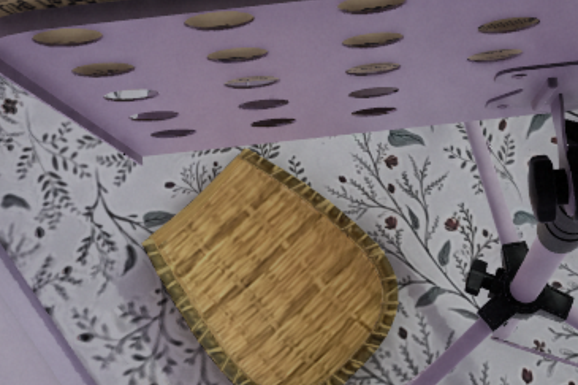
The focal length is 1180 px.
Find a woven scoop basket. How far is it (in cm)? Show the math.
Pixel: (279, 262)
Endpoints: (196, 196), (356, 370)
Apparent span = √((356 − 196)² + (370 − 196)²) = 236 px
Physical span ≈ 20.4 cm
Depth = focal length × physical span ÷ apparent span = 1180 × 20.4 ÷ 236 = 102.0 cm
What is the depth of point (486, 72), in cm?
44.1
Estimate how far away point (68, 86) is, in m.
0.39
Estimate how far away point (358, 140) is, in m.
1.06
